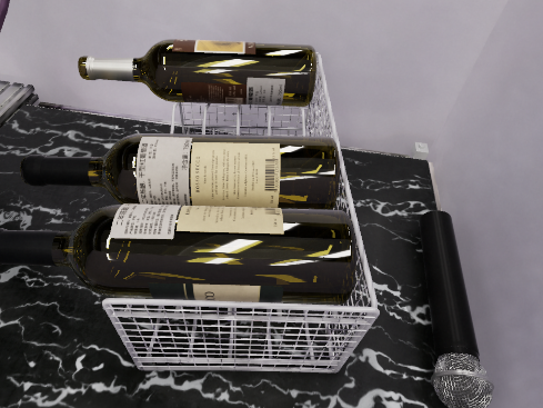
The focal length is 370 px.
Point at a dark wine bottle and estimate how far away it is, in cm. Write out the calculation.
Pixel: (200, 61)
Edges: (77, 66), (316, 76)
Apparent span = √((316 - 77)² + (76 - 66)²) = 239 px
Real span ≈ 29.3 cm
Depth = focal length × real span / apparent span = 370 × 29.3 / 239 = 45.4 cm
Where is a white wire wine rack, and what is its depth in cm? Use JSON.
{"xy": [109, 310], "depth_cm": 27.4}
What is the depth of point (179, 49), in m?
0.436
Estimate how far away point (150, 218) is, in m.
0.272
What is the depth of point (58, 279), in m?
0.440
